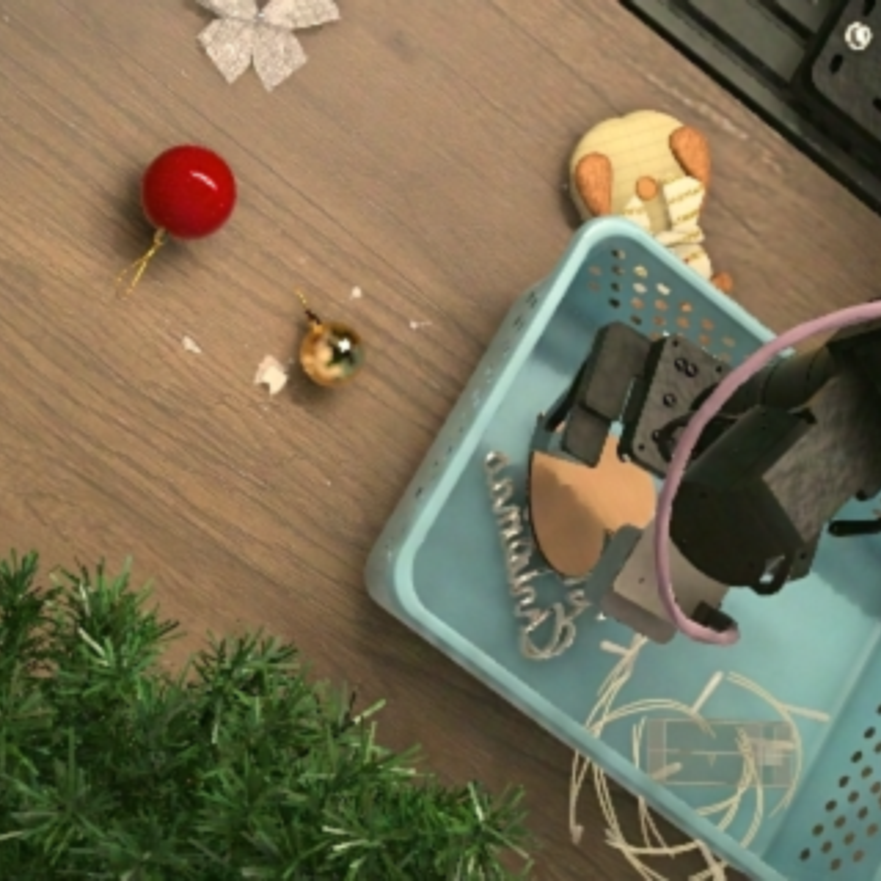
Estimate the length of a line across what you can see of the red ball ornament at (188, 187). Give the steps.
Actual span ≈ 4.5 cm
Edge pixels: (188, 143), (188, 241)
Span in the image = 241 - 143 = 98 px
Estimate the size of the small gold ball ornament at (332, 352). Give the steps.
Actual span ≈ 2.9 cm
Edge pixels: (328, 385), (337, 322)
Span in the image = √((337 - 328)² + (385 - 322)²) = 64 px
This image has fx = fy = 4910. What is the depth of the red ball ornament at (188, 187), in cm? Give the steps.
Distance = focal length × actual span / span in the image = 4910 × 4.5 / 98 = 225.5 cm
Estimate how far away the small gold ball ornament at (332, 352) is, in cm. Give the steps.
Distance = focal length × actual span / span in the image = 4910 × 2.9 / 64 = 222.5 cm
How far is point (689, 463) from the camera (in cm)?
218.2
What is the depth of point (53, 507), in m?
2.228
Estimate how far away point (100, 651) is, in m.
1.925
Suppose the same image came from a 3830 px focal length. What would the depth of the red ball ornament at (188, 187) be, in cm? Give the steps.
Distance = focal length × actual span / span in the image = 3830 × 4.5 / 98 = 175.9 cm
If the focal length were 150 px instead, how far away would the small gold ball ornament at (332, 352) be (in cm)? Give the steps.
Distance = focal length × actual span / span in the image = 150 × 2.9 / 64 = 6.8 cm
